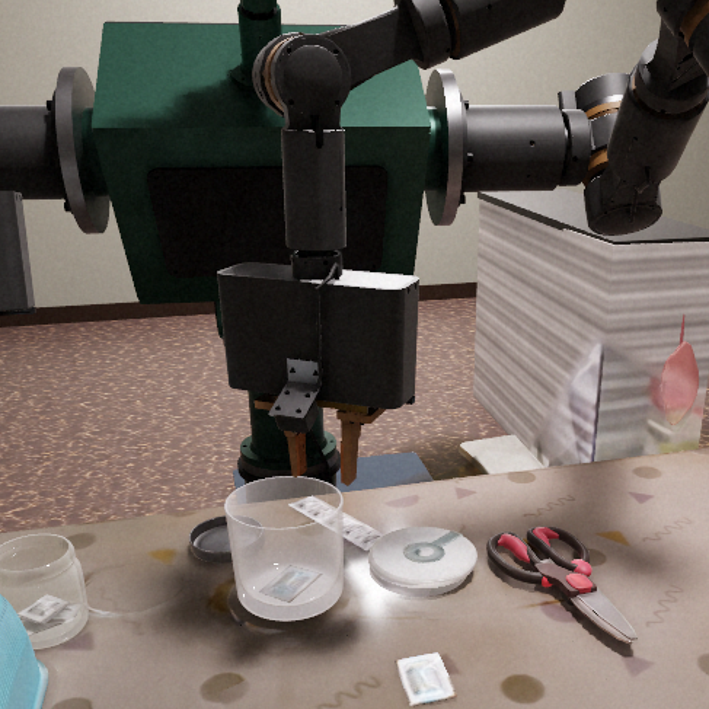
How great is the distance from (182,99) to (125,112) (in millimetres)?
55

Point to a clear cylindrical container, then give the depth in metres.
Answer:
(288, 553), 0.670 metres

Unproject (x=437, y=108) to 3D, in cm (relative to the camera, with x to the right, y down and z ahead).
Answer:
(9.2, -26.6, 94.3)

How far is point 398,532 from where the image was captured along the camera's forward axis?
0.799 m

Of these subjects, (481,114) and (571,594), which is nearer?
(571,594)

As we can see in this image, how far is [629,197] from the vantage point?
35.73 inches

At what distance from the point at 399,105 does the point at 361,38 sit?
10.09 inches

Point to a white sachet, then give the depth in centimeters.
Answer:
[430,679], 61.0 centimeters

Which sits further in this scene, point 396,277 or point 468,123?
point 468,123

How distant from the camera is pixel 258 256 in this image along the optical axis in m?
0.957

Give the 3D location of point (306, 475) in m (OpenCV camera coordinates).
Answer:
(-0.065, 0.164, 1.147)

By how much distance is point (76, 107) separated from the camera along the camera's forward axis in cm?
88.5

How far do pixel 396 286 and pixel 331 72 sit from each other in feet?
0.469

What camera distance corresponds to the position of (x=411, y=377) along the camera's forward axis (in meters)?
0.614

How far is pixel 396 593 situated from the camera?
2.383ft

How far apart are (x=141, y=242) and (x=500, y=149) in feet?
1.301

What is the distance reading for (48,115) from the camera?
0.904 m

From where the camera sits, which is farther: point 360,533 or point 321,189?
point 360,533

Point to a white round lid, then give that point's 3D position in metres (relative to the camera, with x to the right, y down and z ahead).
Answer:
(431,567), at (0.068, 0.189, 0.736)

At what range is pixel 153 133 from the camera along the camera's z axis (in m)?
0.829
